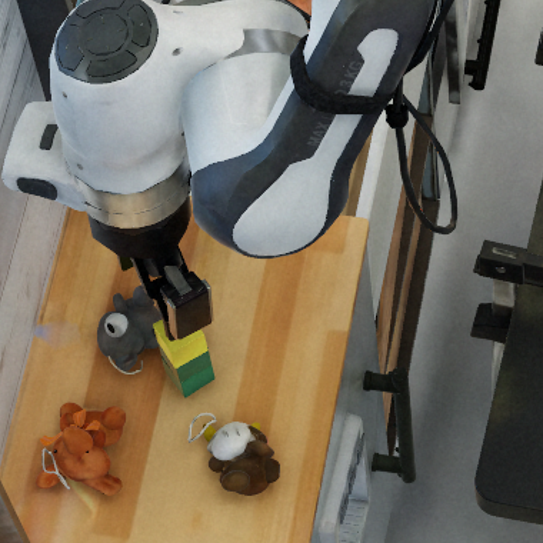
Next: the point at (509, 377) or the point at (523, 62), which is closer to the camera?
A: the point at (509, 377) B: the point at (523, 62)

A: the point at (509, 377)

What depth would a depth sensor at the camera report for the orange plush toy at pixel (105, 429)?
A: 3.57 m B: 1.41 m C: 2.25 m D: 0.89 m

C: 2.25 m

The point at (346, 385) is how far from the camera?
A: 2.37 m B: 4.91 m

A: 2.37 m

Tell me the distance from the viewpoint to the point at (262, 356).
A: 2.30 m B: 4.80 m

A: 2.30 m

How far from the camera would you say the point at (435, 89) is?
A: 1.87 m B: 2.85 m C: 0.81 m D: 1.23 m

B: 2.85 m

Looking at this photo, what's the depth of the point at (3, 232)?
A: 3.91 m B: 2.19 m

B: 2.19 m

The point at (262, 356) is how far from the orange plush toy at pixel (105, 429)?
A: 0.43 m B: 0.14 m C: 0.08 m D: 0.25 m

B: 0.14 m

